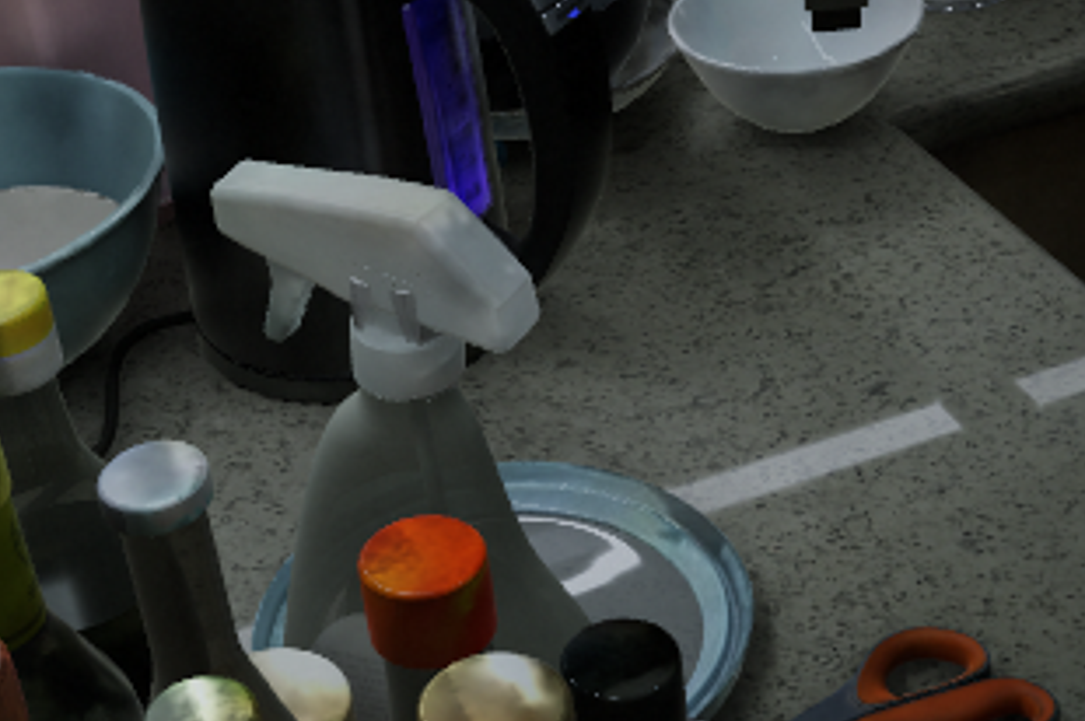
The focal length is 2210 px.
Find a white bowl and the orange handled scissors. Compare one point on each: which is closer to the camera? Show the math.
White bowl: at (834, 75), depth ~ 106.6 cm
Orange handled scissors: at (862, 705), depth ~ 77.4 cm
Comparison: 77.4 < 106.6
Closer: orange handled scissors
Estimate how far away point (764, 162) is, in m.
1.114
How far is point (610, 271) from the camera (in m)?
1.051
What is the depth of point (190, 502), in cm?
51.4
